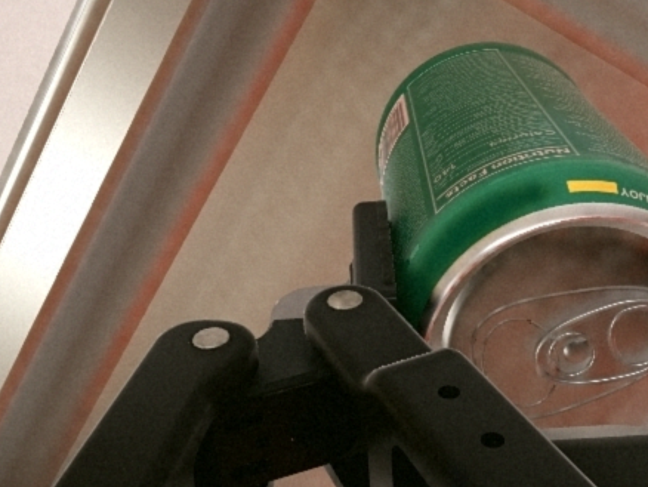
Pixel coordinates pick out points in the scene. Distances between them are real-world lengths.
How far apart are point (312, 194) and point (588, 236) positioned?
0.856 feet

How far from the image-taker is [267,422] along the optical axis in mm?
119

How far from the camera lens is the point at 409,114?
190 mm

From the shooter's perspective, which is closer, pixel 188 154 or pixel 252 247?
pixel 188 154

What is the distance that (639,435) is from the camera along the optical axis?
98 mm

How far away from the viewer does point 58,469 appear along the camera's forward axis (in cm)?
45.6

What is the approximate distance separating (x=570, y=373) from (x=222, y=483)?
5.5 centimetres

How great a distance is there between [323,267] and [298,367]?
0.280 metres

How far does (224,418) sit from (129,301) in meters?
0.299

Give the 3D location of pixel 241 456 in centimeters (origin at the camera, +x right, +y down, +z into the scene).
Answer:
(-1.1, 2.8, 12.0)

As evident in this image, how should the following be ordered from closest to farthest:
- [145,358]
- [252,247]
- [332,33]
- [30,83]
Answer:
[145,358], [30,83], [332,33], [252,247]

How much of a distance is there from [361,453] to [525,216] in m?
0.042

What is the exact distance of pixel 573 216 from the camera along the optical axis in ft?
0.401

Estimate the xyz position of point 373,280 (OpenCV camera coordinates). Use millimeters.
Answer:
(8, 6, 135)

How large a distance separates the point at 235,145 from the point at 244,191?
21 mm

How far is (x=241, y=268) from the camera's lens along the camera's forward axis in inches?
15.81

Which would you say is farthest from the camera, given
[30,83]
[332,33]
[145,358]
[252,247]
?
[252,247]

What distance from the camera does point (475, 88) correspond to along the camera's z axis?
0.177m

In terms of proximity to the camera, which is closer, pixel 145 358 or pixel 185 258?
pixel 145 358

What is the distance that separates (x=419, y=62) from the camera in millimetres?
356

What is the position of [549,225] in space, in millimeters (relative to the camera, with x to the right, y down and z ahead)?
(32, -3, 123)

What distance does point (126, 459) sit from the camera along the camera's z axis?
0.098 metres
